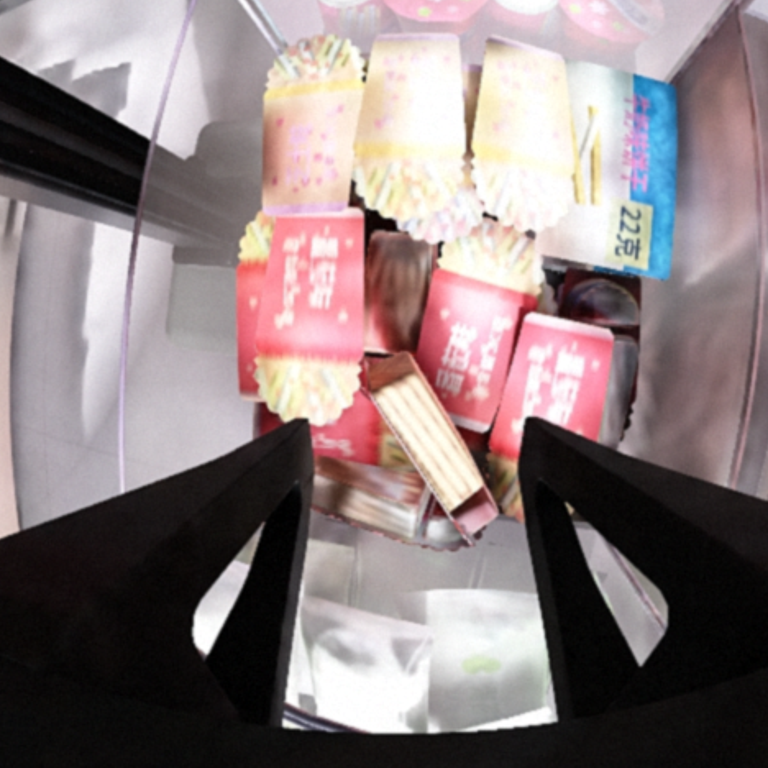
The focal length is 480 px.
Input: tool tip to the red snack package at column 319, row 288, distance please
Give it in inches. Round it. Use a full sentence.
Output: Distance from the claw tips to the red snack package at column 319, row 288 is estimated at 6 inches.
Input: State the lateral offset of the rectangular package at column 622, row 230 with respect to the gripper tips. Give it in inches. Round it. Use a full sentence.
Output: Lining my fingers up with the rectangular package at column 622, row 230 takes a sideways move of 4 inches right.
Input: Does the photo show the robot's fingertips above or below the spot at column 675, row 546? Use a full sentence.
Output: The robot's fingertips appear above the spot at column 675, row 546 in the photo.
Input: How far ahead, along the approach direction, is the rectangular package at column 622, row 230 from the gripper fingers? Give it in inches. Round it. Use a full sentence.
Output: Measured along the approach axis, the fingertips are short of the rectangular package at column 622, row 230 by 6 inches.
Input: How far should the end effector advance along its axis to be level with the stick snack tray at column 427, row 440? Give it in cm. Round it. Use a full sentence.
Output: The fingertips would draw level with the stick snack tray at column 427, row 440 after a forward move of 9 centimetres.
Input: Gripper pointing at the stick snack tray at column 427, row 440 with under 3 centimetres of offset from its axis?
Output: no
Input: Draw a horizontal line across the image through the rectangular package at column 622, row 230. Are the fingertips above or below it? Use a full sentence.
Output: The fingertips appear below the rectangular package at column 622, row 230 in the image.
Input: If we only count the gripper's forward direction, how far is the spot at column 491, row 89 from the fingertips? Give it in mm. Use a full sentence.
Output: The approach depth from the fingertips to the spot at column 491, row 89 is about 174 millimetres.
